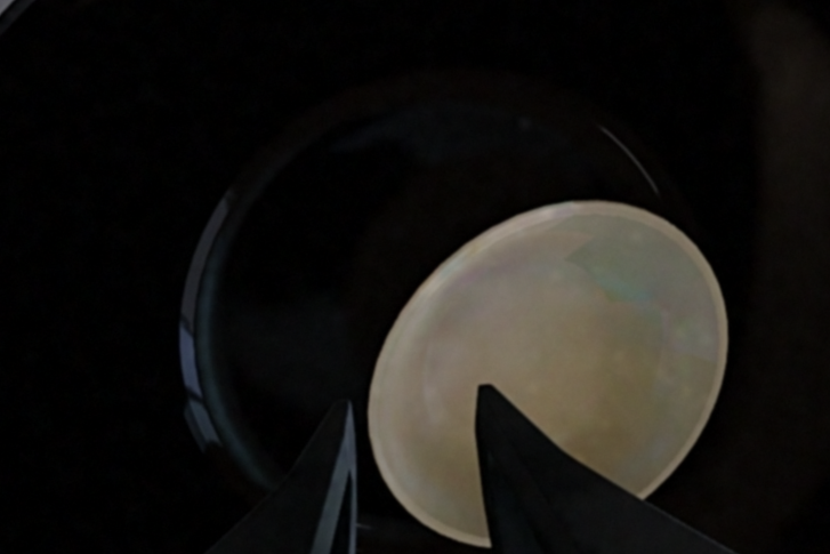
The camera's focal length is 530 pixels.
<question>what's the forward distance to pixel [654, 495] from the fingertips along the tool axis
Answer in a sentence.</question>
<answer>The axial distance from the jaws to pixel [654, 495] is 25 mm.</answer>
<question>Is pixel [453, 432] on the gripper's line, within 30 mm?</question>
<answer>No.</answer>
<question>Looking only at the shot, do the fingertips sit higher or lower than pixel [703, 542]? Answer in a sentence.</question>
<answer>In the shot, the fingertips appear higher than pixel [703, 542].</answer>
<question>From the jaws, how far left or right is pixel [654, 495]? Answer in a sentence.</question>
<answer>Taken left-right from the claw, pixel [654, 495] is located 100 mm right.</answer>
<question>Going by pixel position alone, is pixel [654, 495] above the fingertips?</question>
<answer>No.</answer>
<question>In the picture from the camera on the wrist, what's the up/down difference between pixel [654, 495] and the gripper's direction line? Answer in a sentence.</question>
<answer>In the eye-in-hand camera, the up/down gap between the gripper's aim and pixel [654, 495] is 84 mm down.</answer>
